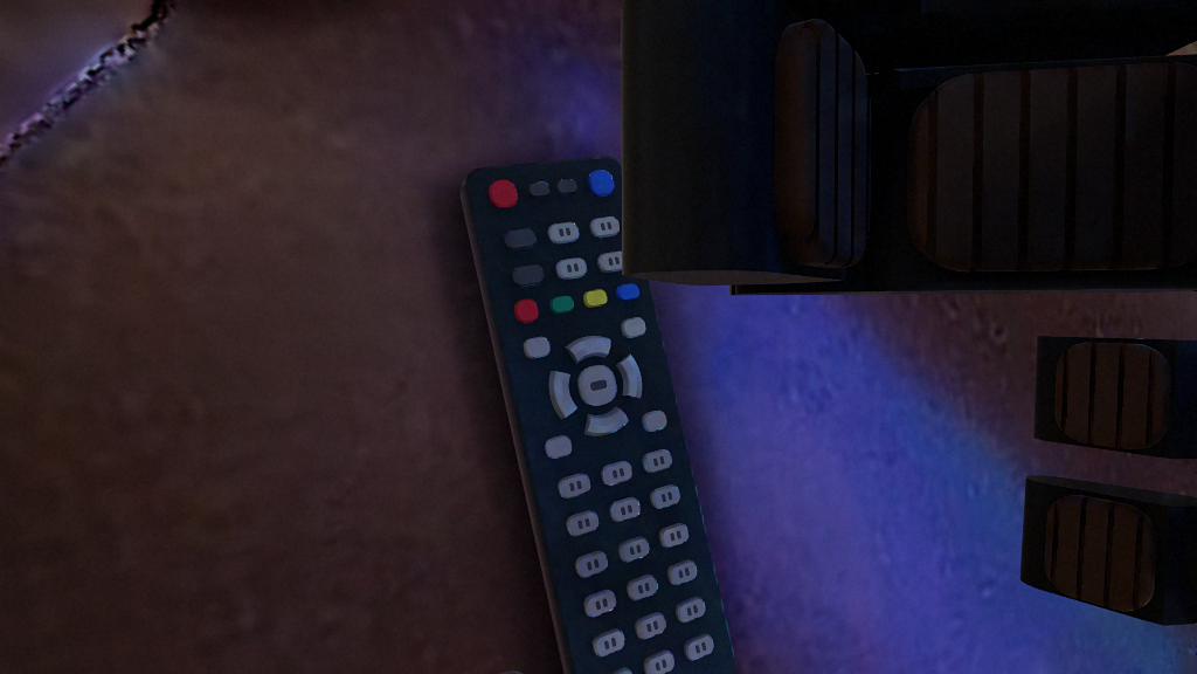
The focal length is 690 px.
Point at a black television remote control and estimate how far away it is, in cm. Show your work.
Pixel: (592, 542)
Endpoints: (513, 441), (677, 405)
Size in pixels = √((677 − 513)² + (441 − 405)²) = 168 px
True size ≈ 4.6 cm
Distance = focal length × true size / size in pixels = 690 × 4.6 / 168 = 18.9 cm
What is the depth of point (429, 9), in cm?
19.5
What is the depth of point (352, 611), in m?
0.17
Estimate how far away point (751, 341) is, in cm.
22.3
